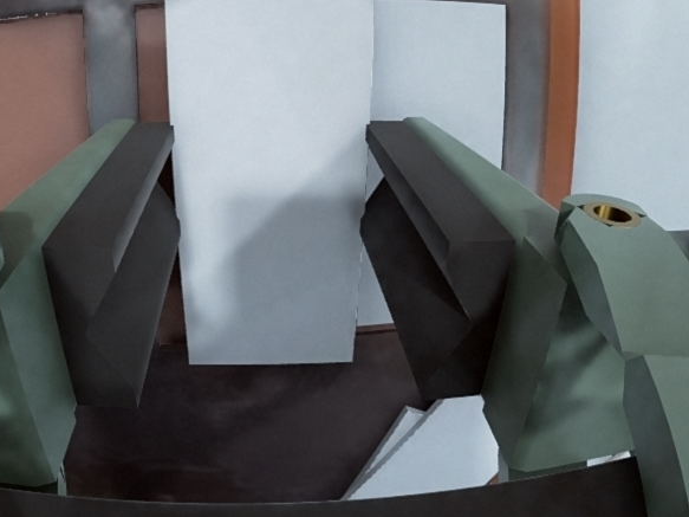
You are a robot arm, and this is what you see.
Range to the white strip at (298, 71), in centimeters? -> about 9.1 centimeters
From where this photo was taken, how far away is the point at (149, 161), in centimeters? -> about 7.5 centimeters
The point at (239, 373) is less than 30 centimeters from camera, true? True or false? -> true
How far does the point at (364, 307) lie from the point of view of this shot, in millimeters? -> about 133 millimeters
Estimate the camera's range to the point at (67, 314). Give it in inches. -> about 2.1 inches
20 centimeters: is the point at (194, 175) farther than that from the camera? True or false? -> false
